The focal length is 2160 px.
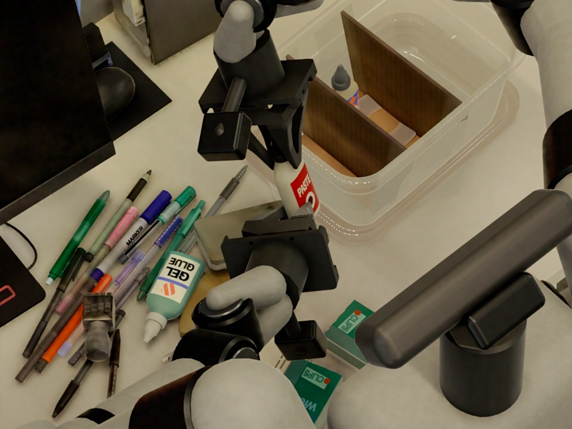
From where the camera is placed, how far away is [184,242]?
2315 millimetres

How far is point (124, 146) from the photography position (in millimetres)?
2389

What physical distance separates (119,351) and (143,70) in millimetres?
369

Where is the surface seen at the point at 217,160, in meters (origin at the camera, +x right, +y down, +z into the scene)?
(-0.063, -0.049, 1.986)

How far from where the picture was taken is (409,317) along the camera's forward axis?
142.2 centimetres

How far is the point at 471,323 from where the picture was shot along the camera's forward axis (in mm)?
1432

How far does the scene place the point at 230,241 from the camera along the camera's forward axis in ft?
6.696

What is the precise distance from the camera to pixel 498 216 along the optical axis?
2.314m

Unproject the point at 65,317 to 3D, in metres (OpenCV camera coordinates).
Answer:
(-0.231, 0.108, 2.259)

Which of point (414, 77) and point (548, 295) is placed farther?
point (414, 77)

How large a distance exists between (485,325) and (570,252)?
13.6 cm

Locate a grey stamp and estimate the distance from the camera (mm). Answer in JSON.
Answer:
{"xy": [99, 346], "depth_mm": 2209}

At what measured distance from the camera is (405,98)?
2.329 m

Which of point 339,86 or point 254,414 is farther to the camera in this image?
point 339,86

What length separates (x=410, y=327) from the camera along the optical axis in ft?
4.662

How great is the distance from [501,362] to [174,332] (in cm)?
81.9

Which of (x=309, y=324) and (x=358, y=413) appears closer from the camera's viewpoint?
(x=358, y=413)

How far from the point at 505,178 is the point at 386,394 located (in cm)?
82.2

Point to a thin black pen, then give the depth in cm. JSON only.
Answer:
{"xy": [59, 292], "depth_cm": 227.7}
